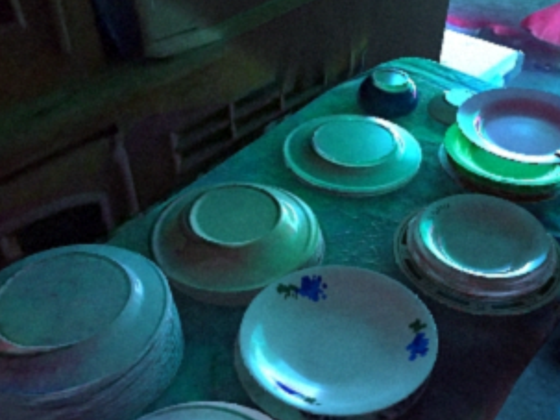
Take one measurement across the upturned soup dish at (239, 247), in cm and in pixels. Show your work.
Real size: about 24.3 cm
Opposite edges: (147, 236), (319, 236)
Size in pixels = 319 - 147 = 172 px
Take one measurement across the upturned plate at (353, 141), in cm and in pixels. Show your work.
Real size: about 24.3 cm
Opposite edges: (284, 152), (420, 152)
Size in pixels = 420 - 284 = 136 px
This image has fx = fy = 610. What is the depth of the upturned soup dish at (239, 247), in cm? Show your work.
Depth = focal length * real size / size in pixels = 610 * 24.3 / 172 = 86.2 cm
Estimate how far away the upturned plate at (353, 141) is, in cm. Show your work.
Depth = focal length * real size / size in pixels = 610 * 24.3 / 136 = 109.0 cm
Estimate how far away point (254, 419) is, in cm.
64.3
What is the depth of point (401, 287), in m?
0.788
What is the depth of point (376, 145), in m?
1.063
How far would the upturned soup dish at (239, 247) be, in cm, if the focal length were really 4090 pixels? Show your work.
Depth = focal length * real size / size in pixels = 4090 * 24.3 / 172 = 577.8 cm
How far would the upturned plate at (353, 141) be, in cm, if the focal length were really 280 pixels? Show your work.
Depth = focal length * real size / size in pixels = 280 * 24.3 / 136 = 50.0 cm
